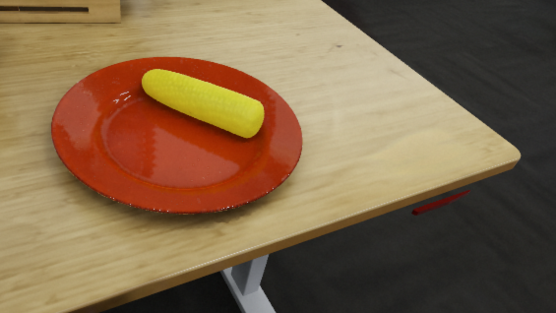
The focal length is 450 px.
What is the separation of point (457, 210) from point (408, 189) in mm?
1381

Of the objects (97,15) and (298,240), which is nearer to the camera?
(298,240)

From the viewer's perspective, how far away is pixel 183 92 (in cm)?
48.6

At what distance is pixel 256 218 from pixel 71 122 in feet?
0.687

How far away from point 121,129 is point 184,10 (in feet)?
1.075

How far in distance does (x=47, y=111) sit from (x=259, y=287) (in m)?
0.928

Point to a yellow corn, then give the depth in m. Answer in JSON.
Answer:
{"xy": [163, 82], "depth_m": 0.492}

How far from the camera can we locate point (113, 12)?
635 mm

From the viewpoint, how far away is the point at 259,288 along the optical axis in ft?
4.180

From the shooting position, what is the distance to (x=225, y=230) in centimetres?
40.2

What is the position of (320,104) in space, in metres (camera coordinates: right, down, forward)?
(0.054, -0.066, 0.588)

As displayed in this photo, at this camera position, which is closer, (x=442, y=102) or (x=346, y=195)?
(x=346, y=195)

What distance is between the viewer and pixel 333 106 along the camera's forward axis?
1.936 feet

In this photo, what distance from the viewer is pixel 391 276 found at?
145.7cm

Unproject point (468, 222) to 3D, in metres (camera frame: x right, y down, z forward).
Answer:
(0.696, 0.244, 1.717)

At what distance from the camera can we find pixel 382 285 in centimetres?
142.0

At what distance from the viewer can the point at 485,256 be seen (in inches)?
63.13

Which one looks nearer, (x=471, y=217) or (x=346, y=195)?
(x=346, y=195)
